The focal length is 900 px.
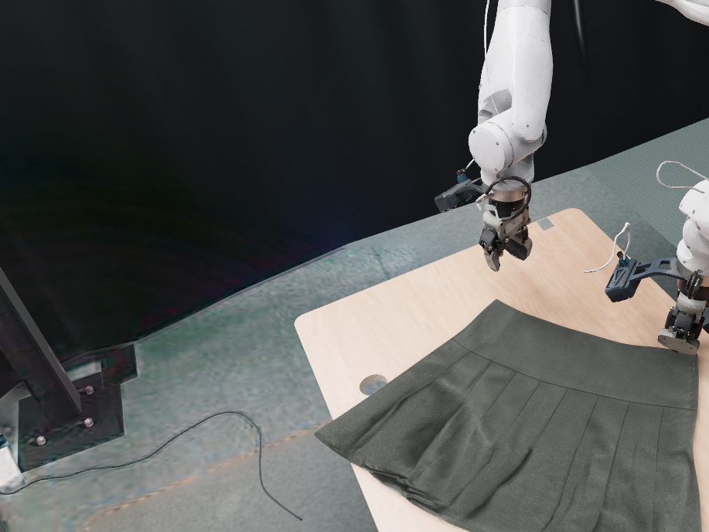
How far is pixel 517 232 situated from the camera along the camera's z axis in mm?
1467

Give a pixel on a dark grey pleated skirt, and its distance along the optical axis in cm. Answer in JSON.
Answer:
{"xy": [560, 430], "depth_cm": 134.3}

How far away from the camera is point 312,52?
8.132 feet

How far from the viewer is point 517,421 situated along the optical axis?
54.13 inches

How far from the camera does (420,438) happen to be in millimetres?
1398

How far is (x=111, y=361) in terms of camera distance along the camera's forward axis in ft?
8.962

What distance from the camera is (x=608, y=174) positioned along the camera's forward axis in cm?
287.6

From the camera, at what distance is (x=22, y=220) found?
247.8 cm

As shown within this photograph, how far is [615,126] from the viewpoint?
9.190 ft

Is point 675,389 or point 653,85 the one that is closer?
point 675,389

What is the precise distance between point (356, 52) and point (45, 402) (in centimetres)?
130.3

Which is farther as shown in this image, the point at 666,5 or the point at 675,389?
the point at 666,5

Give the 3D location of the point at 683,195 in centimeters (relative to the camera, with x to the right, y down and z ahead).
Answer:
(98.2, -21.2, 270.0)

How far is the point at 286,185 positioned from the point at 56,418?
93.9cm

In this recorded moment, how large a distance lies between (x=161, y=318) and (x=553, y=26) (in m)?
1.439

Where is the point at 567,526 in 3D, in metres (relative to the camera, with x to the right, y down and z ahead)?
(0.286, 0.351, 1.214)

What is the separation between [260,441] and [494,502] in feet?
3.784

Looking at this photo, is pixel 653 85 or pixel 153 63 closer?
pixel 153 63
